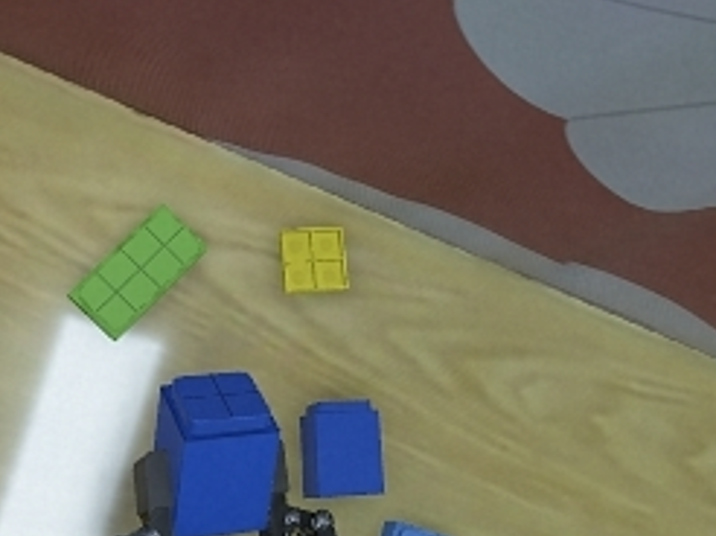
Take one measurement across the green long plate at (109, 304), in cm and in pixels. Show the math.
Actual size ≈ 6.3 cm
Edge pixels: (90, 320), (185, 224)
Apparent size = √((185 − 90)² + (320 − 224)²) = 135 px
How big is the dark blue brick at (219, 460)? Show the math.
Actual size ≈ 5.2 cm
Edge pixels: (207, 373), (230, 535)
Apparent size = √((230 − 207)² + (535 − 373)²) = 164 px
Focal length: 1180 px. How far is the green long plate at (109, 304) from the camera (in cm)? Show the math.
Distance from the camera = focal length × actual size ÷ apparent size = 1180 × 6.3 ÷ 135 = 55.1 cm
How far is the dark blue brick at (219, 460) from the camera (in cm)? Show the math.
Distance from the camera = focal length × actual size ÷ apparent size = 1180 × 5.2 ÷ 164 = 37.4 cm
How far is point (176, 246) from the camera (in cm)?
57.0
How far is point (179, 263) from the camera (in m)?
0.569
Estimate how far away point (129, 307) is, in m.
0.557
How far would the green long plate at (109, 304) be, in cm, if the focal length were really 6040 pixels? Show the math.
Distance from the camera = focal length × actual size ÷ apparent size = 6040 × 6.3 ÷ 135 = 281.9 cm
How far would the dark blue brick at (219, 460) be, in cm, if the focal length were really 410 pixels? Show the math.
Distance from the camera = focal length × actual size ÷ apparent size = 410 × 5.2 ÷ 164 = 13.0 cm
